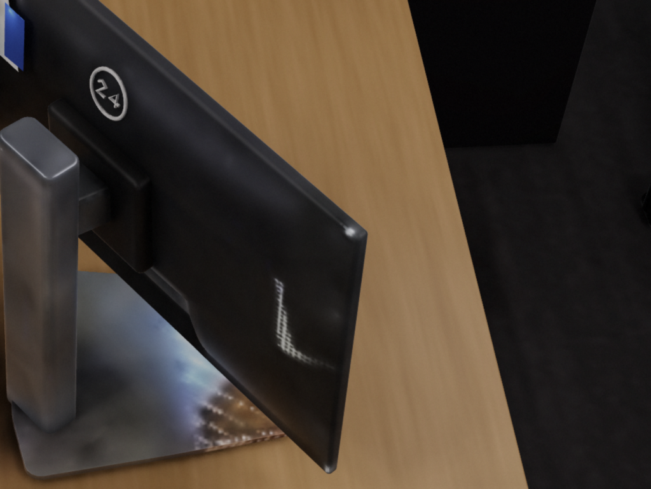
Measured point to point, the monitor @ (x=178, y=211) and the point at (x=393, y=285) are 0.42 m apart.
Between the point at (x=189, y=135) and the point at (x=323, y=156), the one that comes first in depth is the point at (x=189, y=135).
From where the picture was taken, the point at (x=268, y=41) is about 2.09 m away.
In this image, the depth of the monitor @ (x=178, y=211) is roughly 1.51 m.
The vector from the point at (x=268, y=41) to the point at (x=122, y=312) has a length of 0.42 m.
